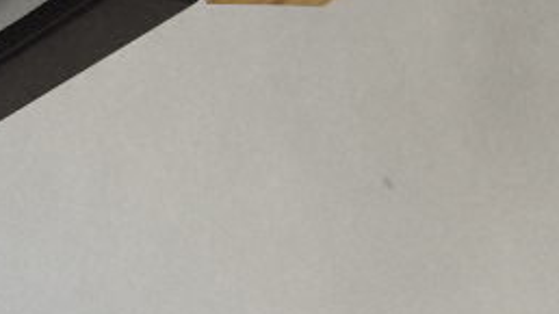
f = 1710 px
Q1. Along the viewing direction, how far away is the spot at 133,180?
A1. It's 0.50 m away.

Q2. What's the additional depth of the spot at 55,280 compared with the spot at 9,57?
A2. It's 0.31 m farther away.

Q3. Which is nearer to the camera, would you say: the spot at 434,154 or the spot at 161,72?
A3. The spot at 434,154 is nearer the lens.

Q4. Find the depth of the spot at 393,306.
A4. About 0.38 m.

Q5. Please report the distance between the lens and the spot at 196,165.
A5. Its depth is about 0.46 m.

